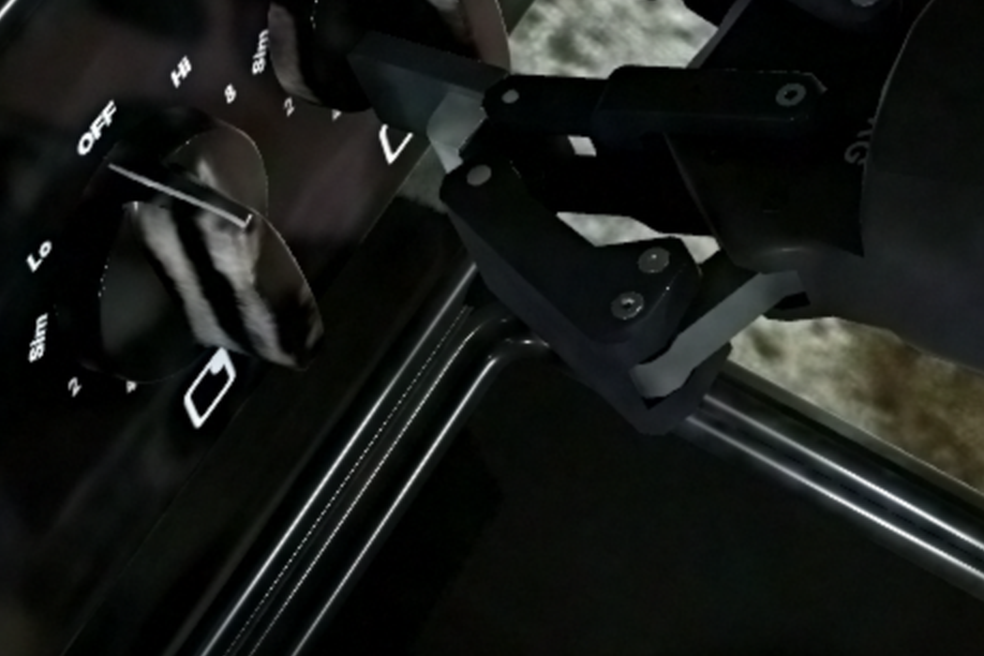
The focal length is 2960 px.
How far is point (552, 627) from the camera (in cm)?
76.6
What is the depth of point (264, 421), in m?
0.72
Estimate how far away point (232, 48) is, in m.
0.57
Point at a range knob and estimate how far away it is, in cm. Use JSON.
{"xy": [144, 273], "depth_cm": 54.8}
